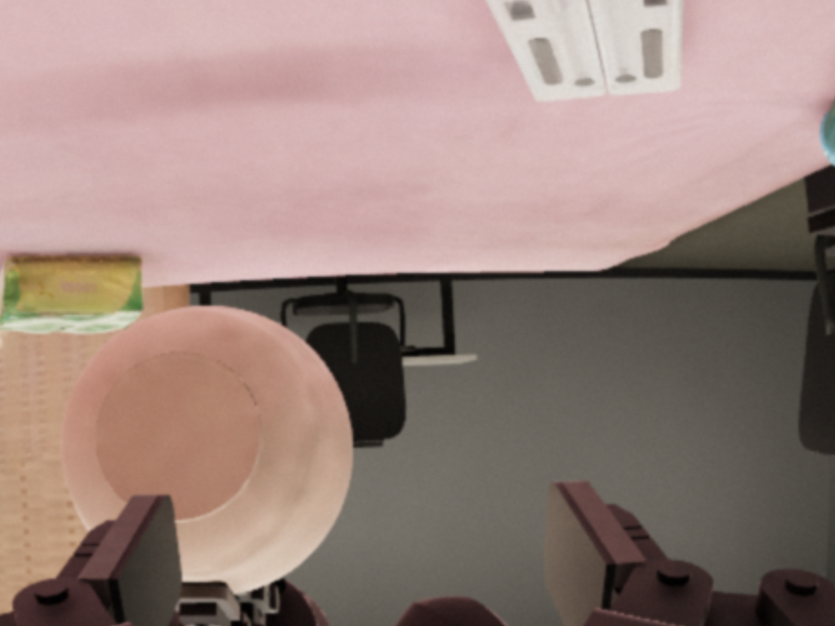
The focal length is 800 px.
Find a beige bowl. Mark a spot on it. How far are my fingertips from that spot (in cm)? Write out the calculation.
Where the fingertips would meet: pixel (361, 532), depth: about 15.3 cm
Beige bowl: pixel (281, 479), depth: about 26.1 cm
Forward = object depth - fingertip depth = 26.1 - 15.3 = 10.8 cm
Right of the fingertips: about -2.3 cm
Down from the fingertips: about -0.4 cm
Total distance = sqrt(forward^2 + right^2 + down^2) = sqrt(10.8^2 + (-2.3)^2 + (-0.4)^2) = 11.0 cm
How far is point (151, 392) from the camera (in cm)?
26.0
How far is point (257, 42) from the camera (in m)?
0.271
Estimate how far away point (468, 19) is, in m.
0.256
